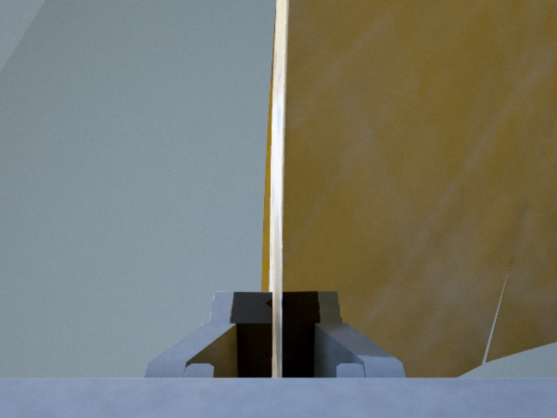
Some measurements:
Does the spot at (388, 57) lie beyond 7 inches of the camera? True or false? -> True
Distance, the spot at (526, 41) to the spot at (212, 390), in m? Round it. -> About 0.32 meters
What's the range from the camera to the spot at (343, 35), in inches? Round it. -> About 13 inches
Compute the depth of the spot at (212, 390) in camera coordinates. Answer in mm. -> About 127 millimeters
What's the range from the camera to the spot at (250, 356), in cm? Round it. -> About 17 centimeters
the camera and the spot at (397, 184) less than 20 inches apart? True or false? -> True
